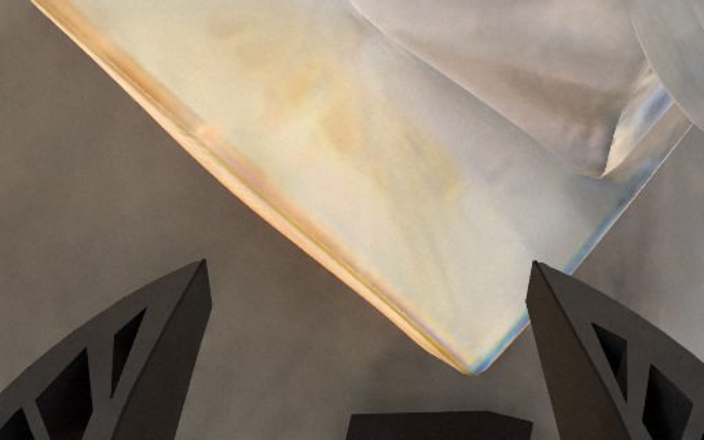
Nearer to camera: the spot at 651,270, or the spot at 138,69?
spot at 138,69

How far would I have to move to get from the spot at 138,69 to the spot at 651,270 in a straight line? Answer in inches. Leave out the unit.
6.8

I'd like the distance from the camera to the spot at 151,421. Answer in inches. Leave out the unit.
4.9

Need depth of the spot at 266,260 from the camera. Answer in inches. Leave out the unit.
10.3

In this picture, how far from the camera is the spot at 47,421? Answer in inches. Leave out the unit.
4.6

